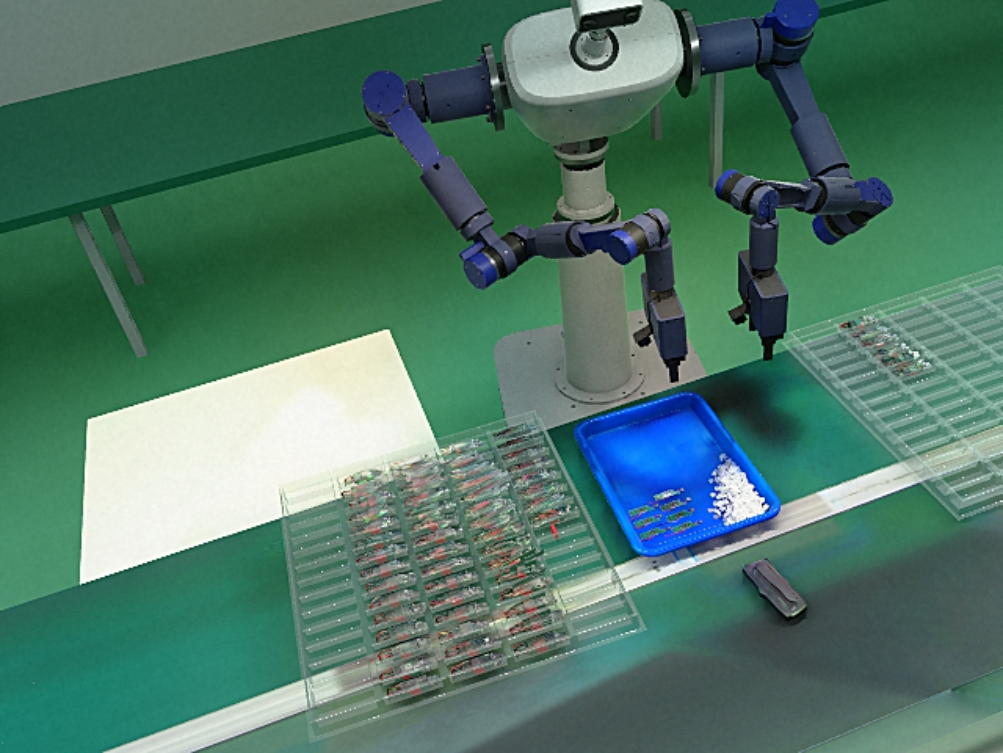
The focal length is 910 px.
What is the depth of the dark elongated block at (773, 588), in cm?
132.7
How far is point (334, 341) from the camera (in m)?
3.31
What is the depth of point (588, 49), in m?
1.65
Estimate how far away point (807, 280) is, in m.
3.22
